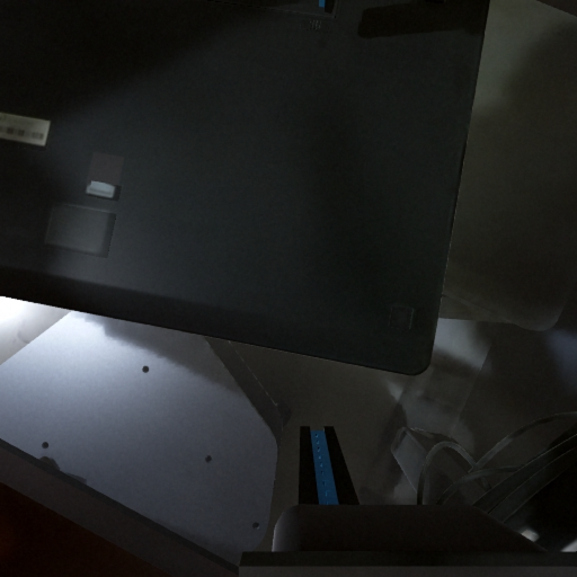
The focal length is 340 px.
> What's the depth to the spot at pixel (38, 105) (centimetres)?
about 19.3 cm
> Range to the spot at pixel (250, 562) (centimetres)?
about 2.1 cm
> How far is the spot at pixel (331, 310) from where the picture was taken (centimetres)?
about 17.8 cm
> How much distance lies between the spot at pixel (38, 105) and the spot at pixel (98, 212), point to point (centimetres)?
about 7.3 cm
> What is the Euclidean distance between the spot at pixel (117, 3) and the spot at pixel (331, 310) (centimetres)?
about 21.4 cm
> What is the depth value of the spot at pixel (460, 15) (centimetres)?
about 18.4 cm
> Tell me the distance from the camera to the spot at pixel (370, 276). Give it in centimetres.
about 17.8 cm
